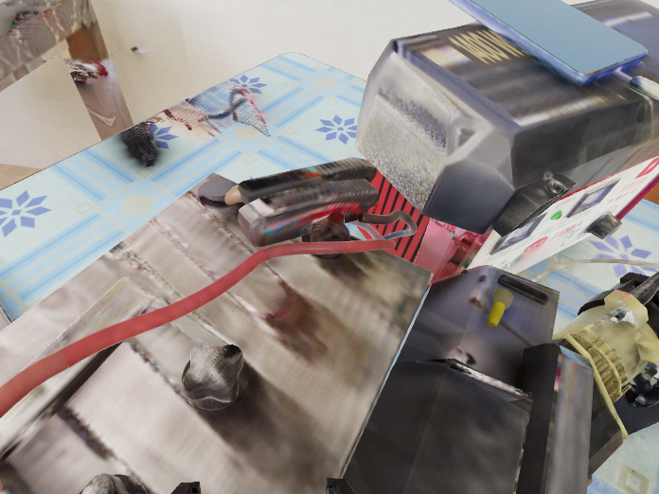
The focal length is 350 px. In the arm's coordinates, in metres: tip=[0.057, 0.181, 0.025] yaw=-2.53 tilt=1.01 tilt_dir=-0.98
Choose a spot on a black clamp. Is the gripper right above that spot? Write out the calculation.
Black clamp: at (288, 196)
Where the gripper would land: (270, 490)
Offset right in the image ≈ 0.004 m
Offset up in the image ≈ 0.106 m
Image right, in the arm's axes = (cos(yaw), sin(yaw)) = (cos(-2.53), sin(-2.53)) = (-0.819, -0.574)
Image up, in the arm's axes = (-sin(yaw), cos(yaw)) = (0.574, -0.819)
Move = offset right · image right + offset up · image up = 0.004 · (-0.819, -0.574) + 0.106 · (0.574, -0.819) = (0.058, -0.089) m
Target = tip + move = (0.057, 0.181) + (0.058, -0.089) = (0.115, 0.092) m
Length of the move = √(0.058² + (-0.089)²) = 0.106 m
Lined up (within 0.02 m)? 0.106 ≥ 0.02, so no
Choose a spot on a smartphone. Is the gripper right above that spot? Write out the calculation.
Smartphone: at (565, 45)
Where the gripper would land: (270, 490)
Offset right in the image ≈ 0.211 m
Offset up in the image ≈ 0.284 m
Image right, in the arm's axes = (cos(yaw), sin(yaw)) = (cos(-2.53), sin(-2.53)) = (-0.819, -0.574)
Image up, in the arm's axes = (-sin(yaw), cos(yaw)) = (0.574, -0.819)
Move = offset right · image right + offset up · image up = 0.211 · (-0.819, -0.574) + 0.284 · (0.574, -0.819) = (-0.010, -0.354) m
Target = tip + move = (0.057, 0.181) + (-0.010, -0.354) = (0.047, -0.173) m
Length of the move = √((-0.010)² + (-0.354)²) = 0.354 m
Lined up (within 0.02 m)? 0.354 ≥ 0.02, so no
